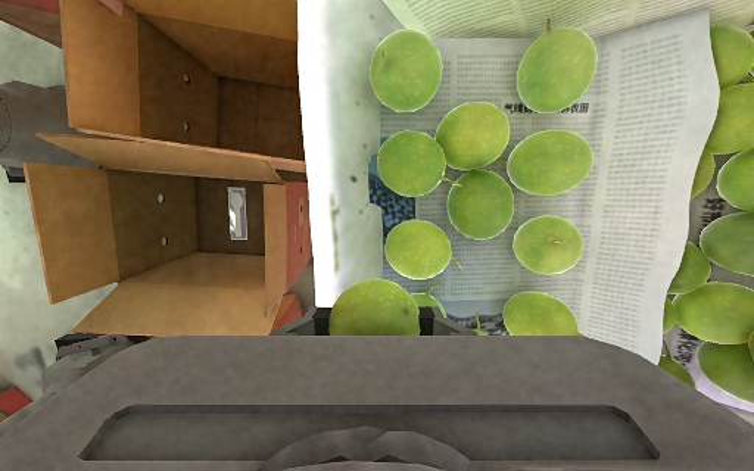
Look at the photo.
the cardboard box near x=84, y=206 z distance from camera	13.5 inches
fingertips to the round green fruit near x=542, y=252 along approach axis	2.1 inches
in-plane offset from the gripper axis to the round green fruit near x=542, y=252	5.4 inches to the right and 1.1 inches up
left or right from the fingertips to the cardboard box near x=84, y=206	Left
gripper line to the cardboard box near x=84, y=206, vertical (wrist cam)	2.3 inches up
